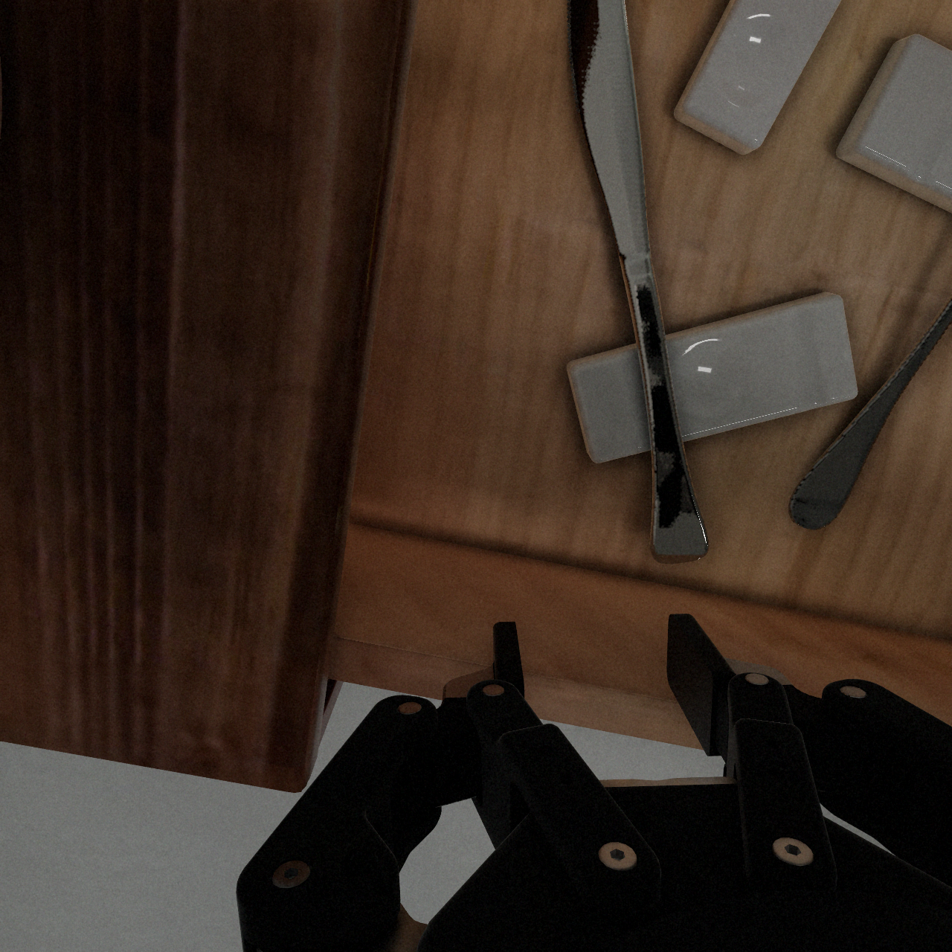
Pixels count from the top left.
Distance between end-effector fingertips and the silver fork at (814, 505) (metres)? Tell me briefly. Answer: Estimated at 0.13 m.
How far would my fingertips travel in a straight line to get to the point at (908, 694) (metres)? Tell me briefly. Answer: 0.13 m.
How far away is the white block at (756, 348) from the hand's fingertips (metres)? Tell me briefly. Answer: 0.13 m.
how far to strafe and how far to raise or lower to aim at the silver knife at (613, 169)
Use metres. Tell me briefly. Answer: Correction is 0.01 m to the right and 0.14 m up.
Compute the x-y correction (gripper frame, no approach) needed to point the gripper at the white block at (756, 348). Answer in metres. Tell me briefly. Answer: You'd move 0.07 m to the right and 0.08 m up.
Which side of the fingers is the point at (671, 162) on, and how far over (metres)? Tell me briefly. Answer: Just about 0.04 m to the right.
